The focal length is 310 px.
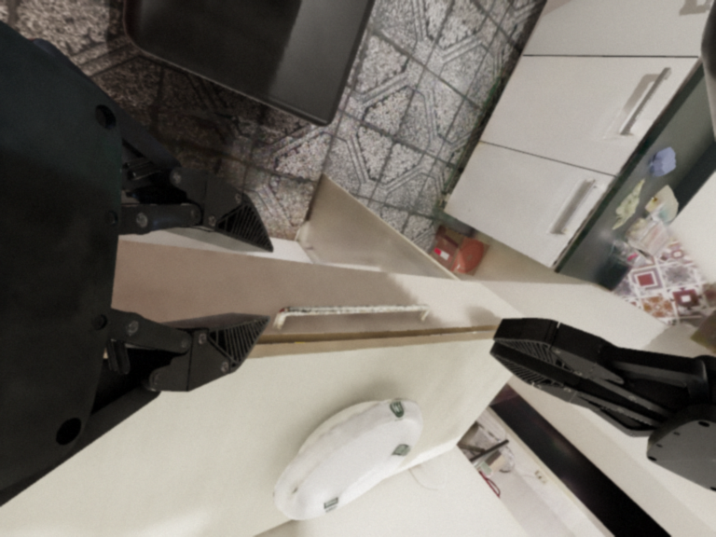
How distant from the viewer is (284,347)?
0.280 m

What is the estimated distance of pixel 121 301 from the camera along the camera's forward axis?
24.4 centimetres

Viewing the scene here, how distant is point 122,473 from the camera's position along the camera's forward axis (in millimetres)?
252

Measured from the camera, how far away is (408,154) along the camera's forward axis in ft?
5.083

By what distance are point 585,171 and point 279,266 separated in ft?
4.336

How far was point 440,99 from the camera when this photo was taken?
1476 mm

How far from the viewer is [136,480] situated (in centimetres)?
26.5

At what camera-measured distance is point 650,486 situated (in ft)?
3.306

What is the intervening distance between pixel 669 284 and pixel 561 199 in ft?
2.073

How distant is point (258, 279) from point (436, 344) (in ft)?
0.790

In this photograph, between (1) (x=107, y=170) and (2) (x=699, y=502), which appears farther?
(2) (x=699, y=502)

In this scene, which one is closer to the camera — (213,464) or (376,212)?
(213,464)

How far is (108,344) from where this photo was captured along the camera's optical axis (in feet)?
0.307

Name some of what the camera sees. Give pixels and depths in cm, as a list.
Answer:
- reddish-brown box (447, 240): 189.8 cm
- cabinet (522, 193): 137.6 cm
- pale green scrap (631, 204): 117.7 cm

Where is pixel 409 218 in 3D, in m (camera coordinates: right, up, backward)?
(0.300, 0.290, -1.783)

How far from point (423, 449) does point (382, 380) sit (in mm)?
361

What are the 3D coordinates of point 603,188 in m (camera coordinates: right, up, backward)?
(0.915, 0.297, -1.144)
